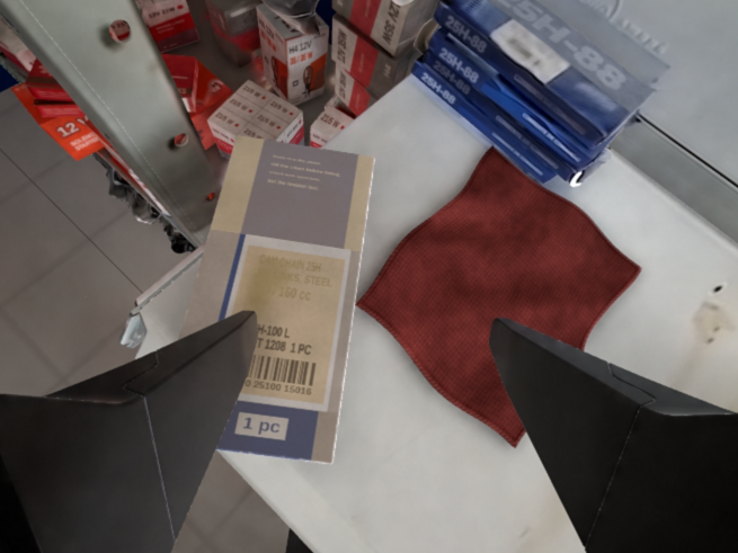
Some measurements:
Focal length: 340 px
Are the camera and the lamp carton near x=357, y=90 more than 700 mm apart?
No.
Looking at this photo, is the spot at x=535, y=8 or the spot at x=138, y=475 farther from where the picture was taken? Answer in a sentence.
The spot at x=535, y=8 sits farther back.
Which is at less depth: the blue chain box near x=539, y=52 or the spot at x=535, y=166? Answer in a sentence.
The closer one is the blue chain box near x=539, y=52.
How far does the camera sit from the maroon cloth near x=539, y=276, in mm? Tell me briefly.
214 mm, roughly.
